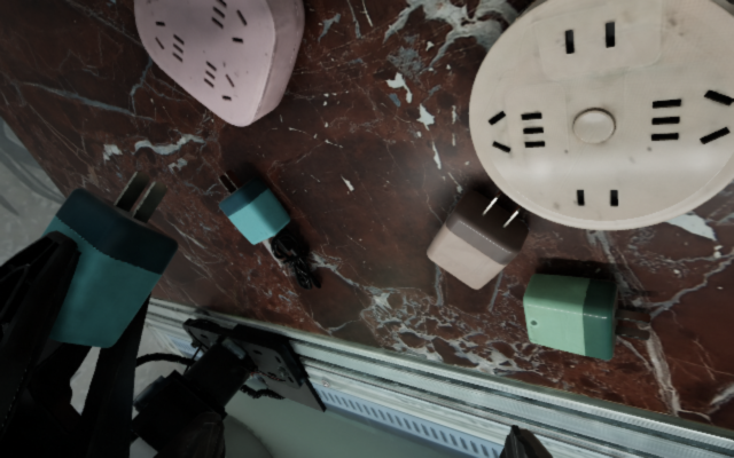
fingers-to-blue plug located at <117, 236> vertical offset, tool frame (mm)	up: 16
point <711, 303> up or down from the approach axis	down
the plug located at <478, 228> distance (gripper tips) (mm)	157
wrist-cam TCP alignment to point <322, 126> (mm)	left: 38, then up: 14
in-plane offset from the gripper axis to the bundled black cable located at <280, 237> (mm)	left: 81, then down: 84
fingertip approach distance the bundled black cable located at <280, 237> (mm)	244
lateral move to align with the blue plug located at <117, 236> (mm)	left: 85
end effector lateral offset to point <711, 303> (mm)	right: 167
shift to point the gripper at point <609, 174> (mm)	right: 93, then up: 23
